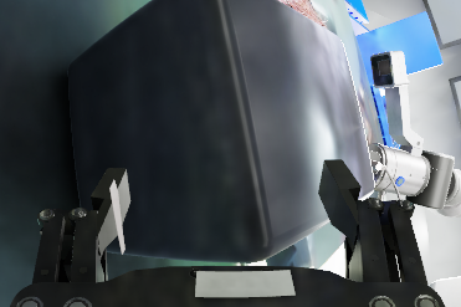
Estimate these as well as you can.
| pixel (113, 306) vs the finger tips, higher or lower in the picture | Lower. |
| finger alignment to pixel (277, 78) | 1 in right, 1 in up. |
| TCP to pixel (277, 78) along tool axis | 3 in. |
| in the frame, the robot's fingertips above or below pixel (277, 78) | Below. |
